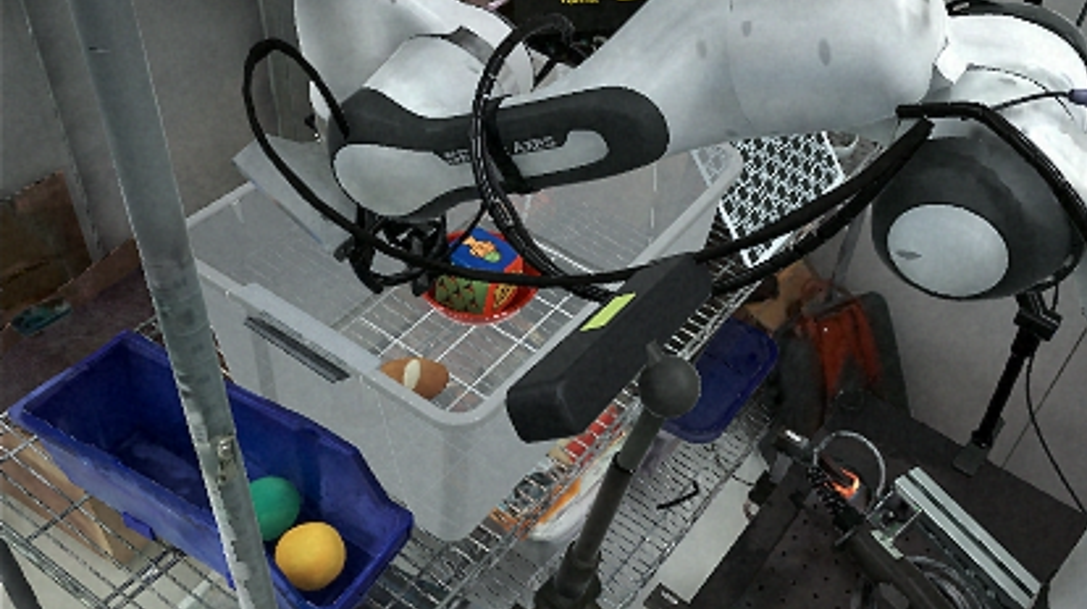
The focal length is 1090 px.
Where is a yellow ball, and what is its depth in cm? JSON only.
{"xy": [305, 557], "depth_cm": 105.6}
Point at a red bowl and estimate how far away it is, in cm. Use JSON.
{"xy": [526, 295], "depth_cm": 139.4}
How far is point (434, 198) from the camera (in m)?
0.746
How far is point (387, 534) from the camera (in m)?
1.109
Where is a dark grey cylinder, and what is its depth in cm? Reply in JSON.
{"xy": [878, 560], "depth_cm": 110.8}
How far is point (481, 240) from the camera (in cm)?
135.6
